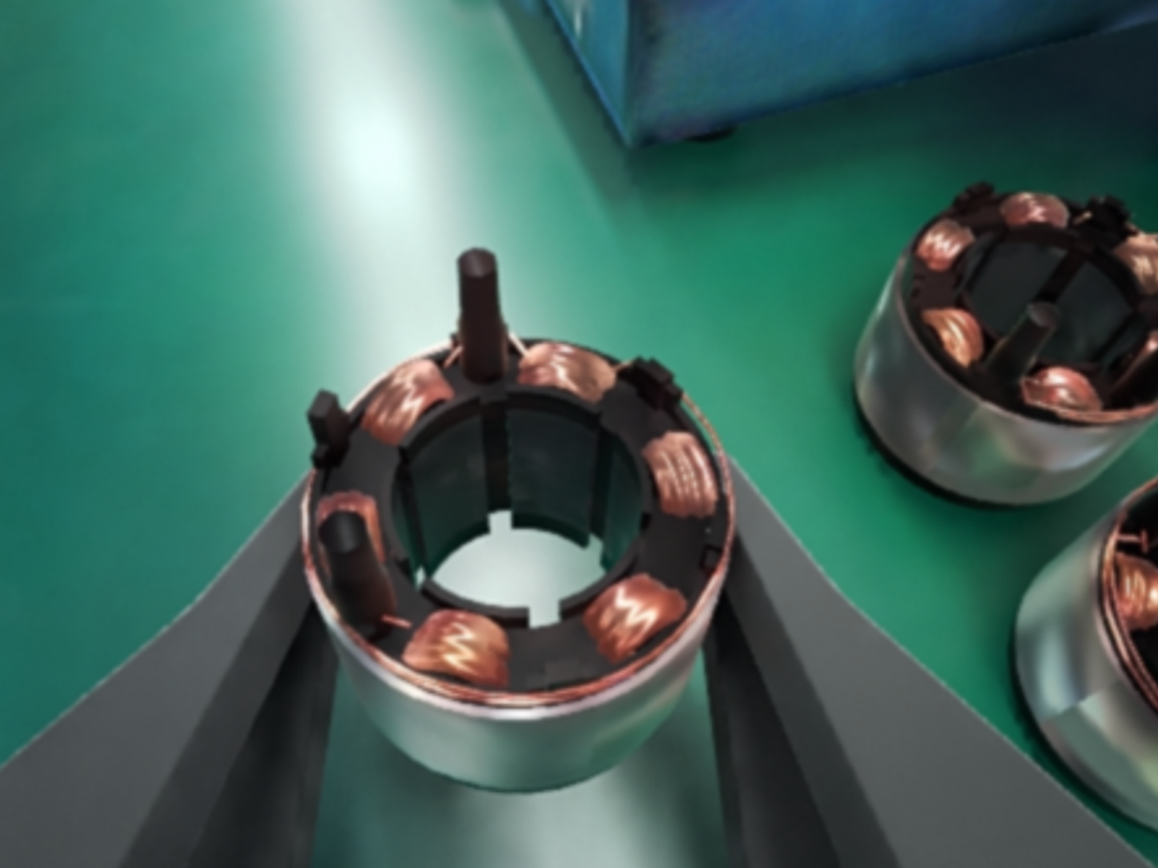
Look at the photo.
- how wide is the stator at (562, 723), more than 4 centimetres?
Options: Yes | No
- Yes
